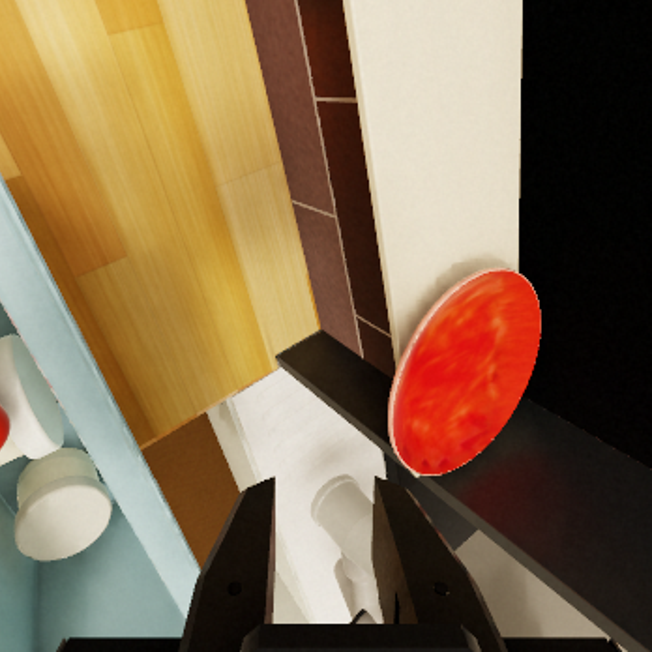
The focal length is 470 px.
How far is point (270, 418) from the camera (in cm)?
35.1
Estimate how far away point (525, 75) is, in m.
0.177
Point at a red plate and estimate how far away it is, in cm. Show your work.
Position in the image: (474, 349)
Opposite edges: (413, 471), (514, 270)
Size in pixels = sqrt((514 - 413)**2 + (471 - 270)**2) = 225 px
Actual size ~ 9.6 cm
Depth = focal length * actual size / size in pixels = 470 * 9.6 / 225 = 20.1 cm
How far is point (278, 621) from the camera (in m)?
0.523
